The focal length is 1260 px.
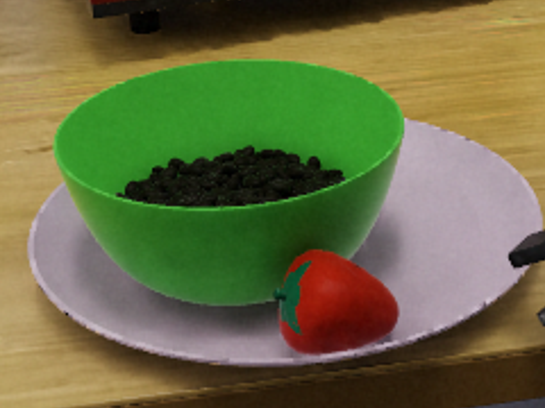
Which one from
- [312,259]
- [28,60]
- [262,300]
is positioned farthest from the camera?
[28,60]

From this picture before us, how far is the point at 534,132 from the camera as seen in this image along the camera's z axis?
72.0cm

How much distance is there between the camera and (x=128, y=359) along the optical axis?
0.546 metres

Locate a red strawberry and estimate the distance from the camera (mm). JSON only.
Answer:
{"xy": [332, 311], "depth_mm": 499}

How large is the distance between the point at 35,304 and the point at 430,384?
0.188m

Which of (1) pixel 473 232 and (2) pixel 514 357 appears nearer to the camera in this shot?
(2) pixel 514 357

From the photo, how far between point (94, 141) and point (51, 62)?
0.860ft

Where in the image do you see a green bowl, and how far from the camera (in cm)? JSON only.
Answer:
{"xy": [312, 96], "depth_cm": 63.4}

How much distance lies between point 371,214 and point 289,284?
58 mm

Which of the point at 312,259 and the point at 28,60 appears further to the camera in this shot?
the point at 28,60

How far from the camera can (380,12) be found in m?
0.906

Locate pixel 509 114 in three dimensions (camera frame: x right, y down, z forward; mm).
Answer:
(140, -53, 743)

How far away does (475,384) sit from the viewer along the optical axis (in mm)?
543

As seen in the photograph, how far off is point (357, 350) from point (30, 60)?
43.3cm

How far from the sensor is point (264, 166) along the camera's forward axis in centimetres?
62.1

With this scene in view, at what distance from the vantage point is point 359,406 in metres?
0.540

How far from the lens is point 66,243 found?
2.037ft

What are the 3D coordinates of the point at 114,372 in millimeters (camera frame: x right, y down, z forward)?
(-67, 72, 538)

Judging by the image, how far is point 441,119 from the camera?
2.437ft
